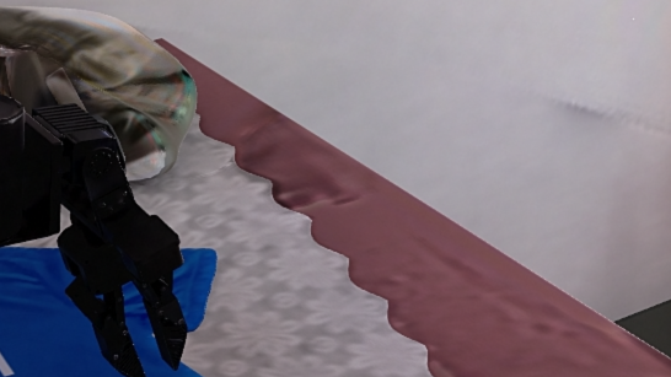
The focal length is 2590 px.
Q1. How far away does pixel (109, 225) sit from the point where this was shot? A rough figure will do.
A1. About 2.2 metres.

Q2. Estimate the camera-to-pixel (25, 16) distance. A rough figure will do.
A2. Depth: 3.0 metres.

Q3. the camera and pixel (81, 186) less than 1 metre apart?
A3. No

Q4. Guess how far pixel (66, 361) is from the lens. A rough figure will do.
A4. It's 2.5 metres away.

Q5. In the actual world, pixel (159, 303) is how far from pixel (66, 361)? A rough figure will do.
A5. About 0.2 metres, straight-line.

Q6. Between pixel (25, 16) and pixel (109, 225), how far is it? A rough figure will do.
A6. 0.8 metres

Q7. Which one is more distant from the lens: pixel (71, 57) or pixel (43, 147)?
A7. My answer is pixel (71, 57).

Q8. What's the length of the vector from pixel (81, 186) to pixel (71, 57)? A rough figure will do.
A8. About 0.7 metres, straight-line.

